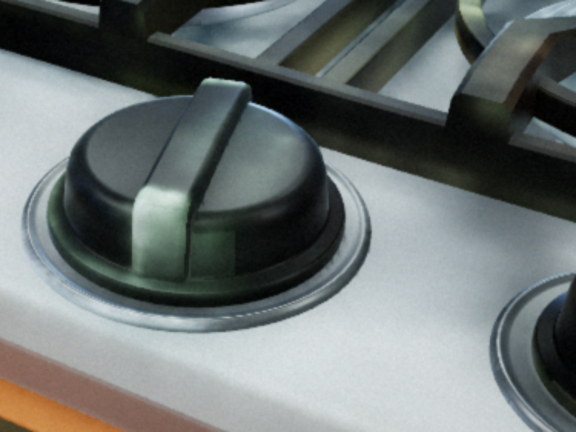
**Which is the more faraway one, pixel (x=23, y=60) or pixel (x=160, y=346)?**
Pixel (x=23, y=60).

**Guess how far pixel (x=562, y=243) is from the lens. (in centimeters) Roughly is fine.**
Estimated at 21 cm.

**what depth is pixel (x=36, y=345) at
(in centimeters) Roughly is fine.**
Approximately 19 cm.

